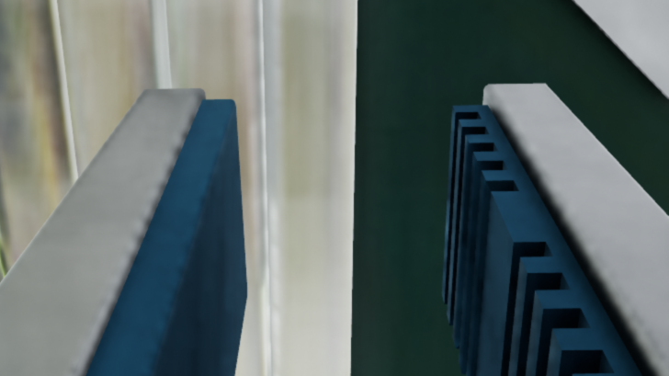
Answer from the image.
Where does pixel (x=16, y=116) sit laterally compared with the fingertips? Reply in plain English. For the fingers to line up with pixel (x=16, y=116), the hand should shift 0.04 m to the left.
What move do the gripper fingers need, in their own frame, to reach the long rectangular housing near (x=315, y=75)? Reply in plain English. The displacement from the fingertips to the long rectangular housing near (x=315, y=75) in the end-effector frame is 0.00 m to the left, 0.01 m up and 0.03 m forward.
Suppose you drive the end effector forward by 0.051 m. Would you still come up short of pixel (x=319, y=179)? No.
In the approach direction, what's the distance between the fingertips and pixel (x=16, y=116)? Reply in plain English. Looking down the gripper's axis, the fingertips are behind pixel (x=16, y=116) by 0.03 m.
Does the ray from the fingers go within 0.02 m of pixel (x=319, y=179)? Yes.
